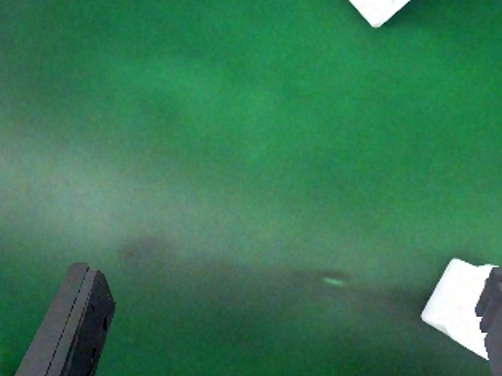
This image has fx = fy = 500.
- the spot at x=253, y=191 lateral side vs the fingertips: Left.
- forward gap from the jaw tips along the gripper's pointing direction to the spot at x=291, y=343: 7.9 cm.
- end effector to the spot at x=253, y=191 axial: 14.0 cm.
- lateral gap from the gripper to the spot at x=291, y=343: 0.6 cm to the left.
